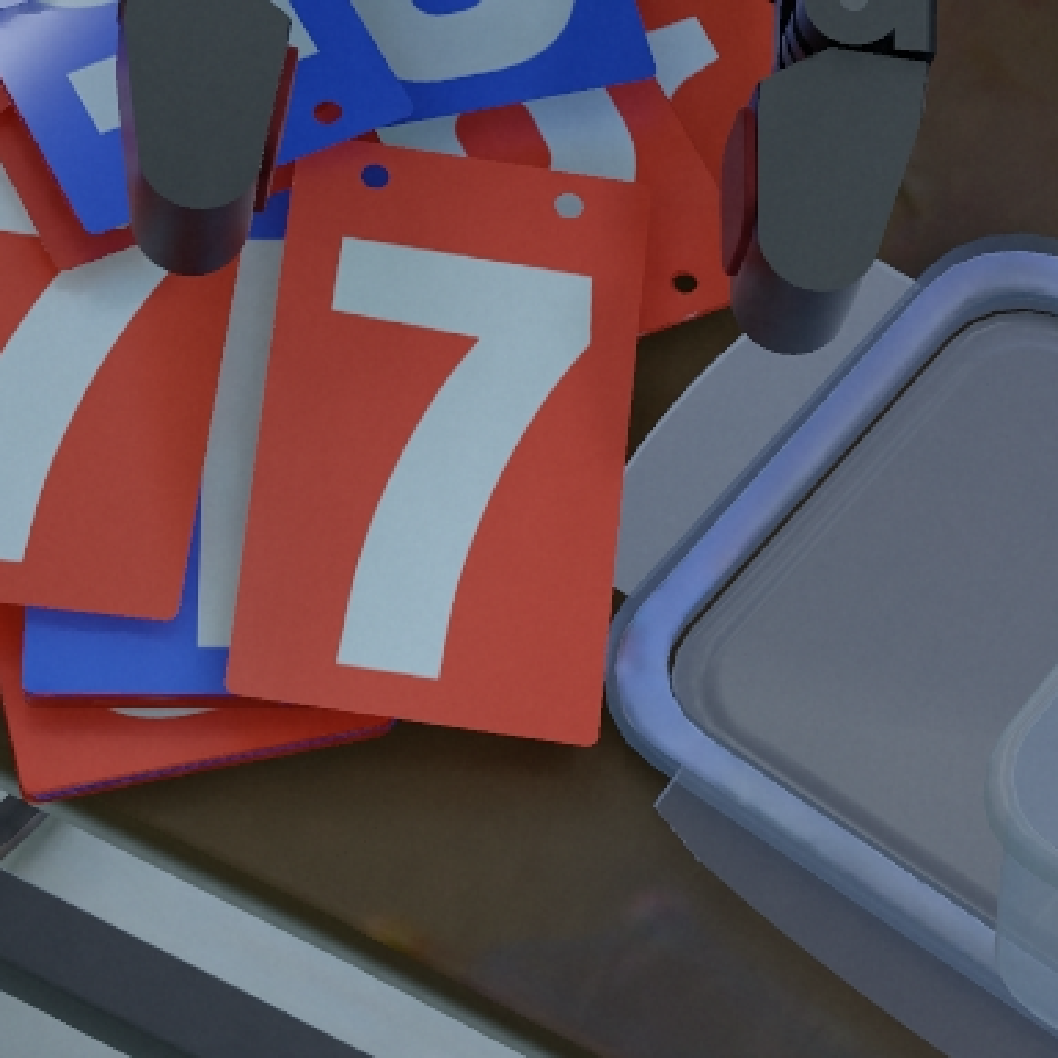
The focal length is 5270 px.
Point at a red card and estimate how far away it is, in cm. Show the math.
Position in the image: (483, 615)
Edge pixels: (261, 415), (625, 463)
Size in the image = √((625 - 261)² + (463 - 415)²) = 367 px
Physical size ≈ 7.8 cm
Distance = focal length · physical size / size in the image = 5270 · 7.8 / 367 = 112.0 cm
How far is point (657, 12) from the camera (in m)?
1.203
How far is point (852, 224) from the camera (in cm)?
107.9
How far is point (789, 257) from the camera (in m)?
1.076
